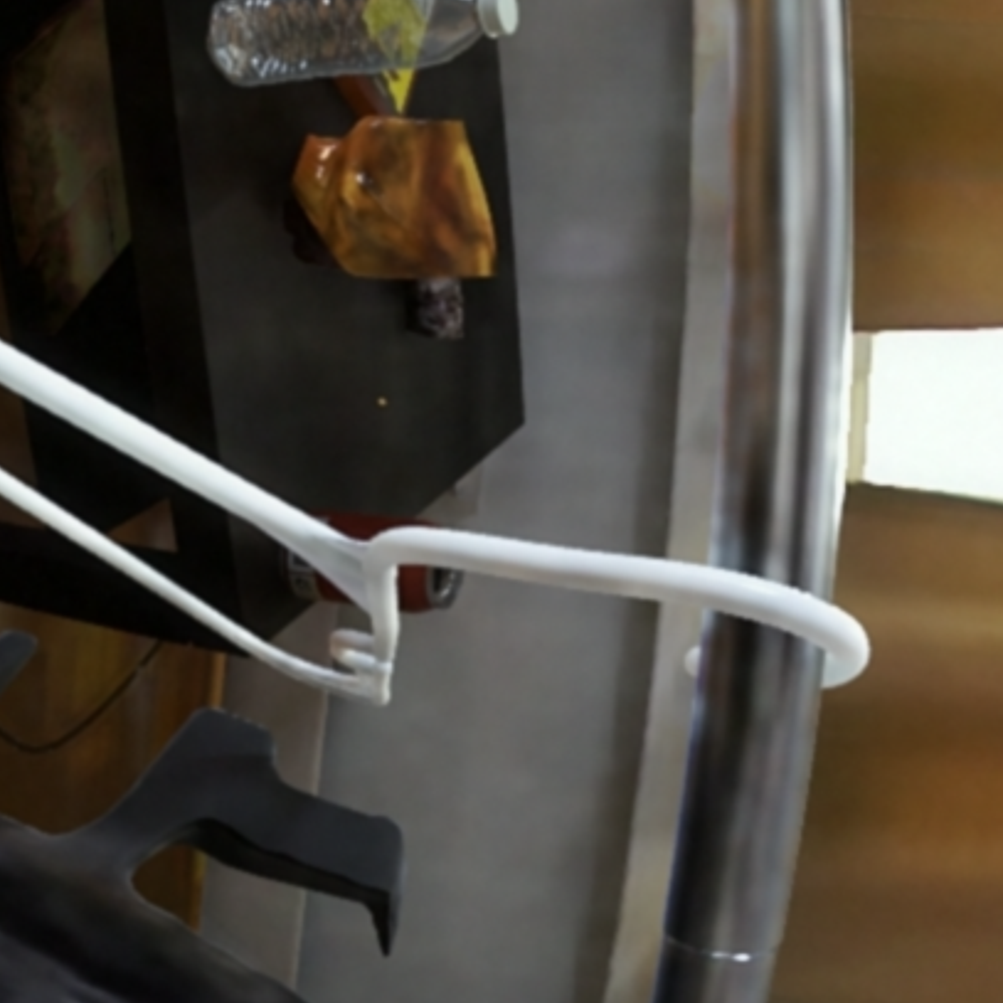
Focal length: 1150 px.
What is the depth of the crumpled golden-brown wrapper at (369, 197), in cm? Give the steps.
Real size ≈ 13.1 cm
Endpoints: (296, 197), (484, 197)
Size in pixels = 484 - 296 = 188 px
Depth = focal length × real size / size in pixels = 1150 × 13.1 / 188 = 80.1 cm
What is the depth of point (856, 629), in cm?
17.6
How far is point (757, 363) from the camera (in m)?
0.192
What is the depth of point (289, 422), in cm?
82.5
